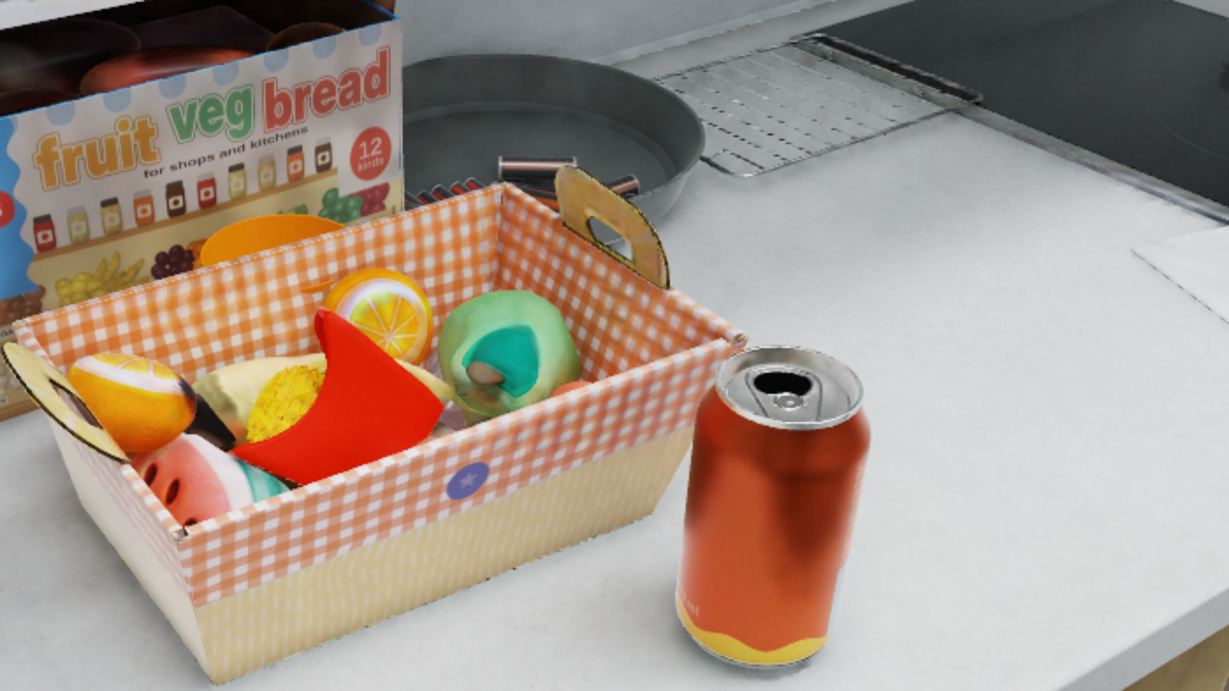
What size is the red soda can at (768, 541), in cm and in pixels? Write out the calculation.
Real size ≈ 12.8 cm
Edges: (753, 667), (793, 346)
Size in pixels = √((793 − 753)² + (667 − 346)²) = 323 px
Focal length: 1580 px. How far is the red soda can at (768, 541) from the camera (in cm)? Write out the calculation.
Distance = focal length × real size / size in pixels = 1580 × 12.8 / 323 = 62.6 cm
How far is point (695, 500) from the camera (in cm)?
61.2
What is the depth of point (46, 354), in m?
0.664
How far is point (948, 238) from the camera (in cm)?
93.7
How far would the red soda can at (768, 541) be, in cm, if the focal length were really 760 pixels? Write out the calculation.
Distance = focal length × real size / size in pixels = 760 × 12.8 / 323 = 30.1 cm
